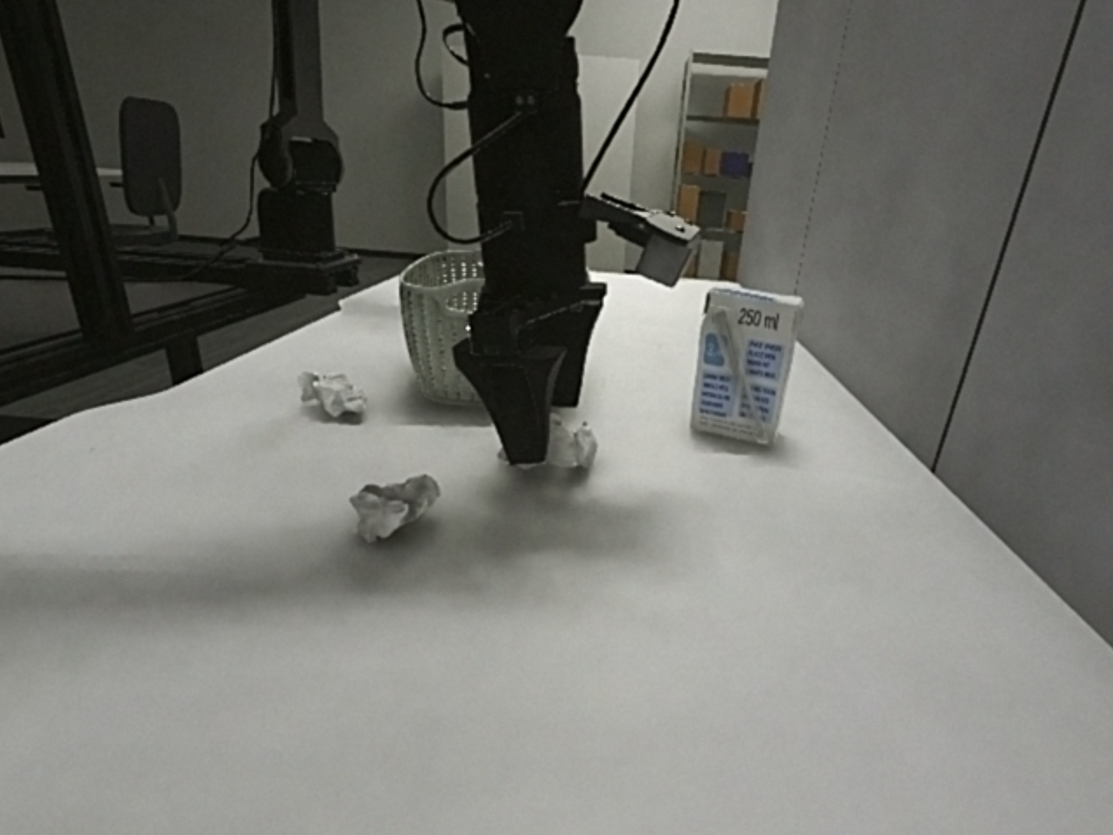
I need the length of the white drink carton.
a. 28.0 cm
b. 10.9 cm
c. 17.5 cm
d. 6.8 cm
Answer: b. 10.9 cm
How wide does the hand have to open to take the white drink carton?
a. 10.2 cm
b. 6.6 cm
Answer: b. 6.6 cm
